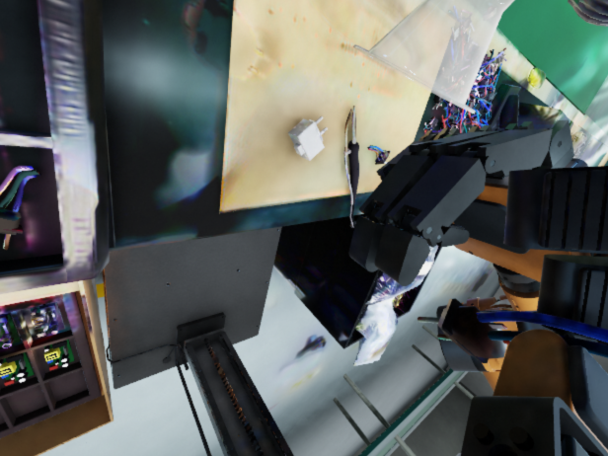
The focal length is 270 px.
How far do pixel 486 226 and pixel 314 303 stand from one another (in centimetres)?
98.0

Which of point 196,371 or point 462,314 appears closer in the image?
point 462,314

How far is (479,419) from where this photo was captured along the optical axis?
6.9 cm

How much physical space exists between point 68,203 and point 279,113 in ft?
0.819

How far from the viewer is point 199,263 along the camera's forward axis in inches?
33.69

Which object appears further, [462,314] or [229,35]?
[229,35]

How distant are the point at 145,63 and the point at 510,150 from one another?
0.308 metres

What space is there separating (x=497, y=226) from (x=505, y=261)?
61 mm

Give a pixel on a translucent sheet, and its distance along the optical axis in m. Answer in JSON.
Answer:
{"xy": [449, 32], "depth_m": 0.284}

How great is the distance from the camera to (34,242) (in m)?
0.228

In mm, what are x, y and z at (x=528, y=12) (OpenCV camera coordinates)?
(517, -496, 616)

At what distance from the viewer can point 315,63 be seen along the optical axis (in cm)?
35.4

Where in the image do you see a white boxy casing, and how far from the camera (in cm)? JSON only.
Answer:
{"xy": [300, 137], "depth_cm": 36.1}

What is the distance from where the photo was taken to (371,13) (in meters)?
0.369

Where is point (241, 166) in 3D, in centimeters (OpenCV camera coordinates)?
(-8.3, -8.2, 36.0)

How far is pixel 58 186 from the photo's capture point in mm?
205

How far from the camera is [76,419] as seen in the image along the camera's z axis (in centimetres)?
68.5

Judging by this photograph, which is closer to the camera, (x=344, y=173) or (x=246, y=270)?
(x=344, y=173)

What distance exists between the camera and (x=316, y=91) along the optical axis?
14.75 inches
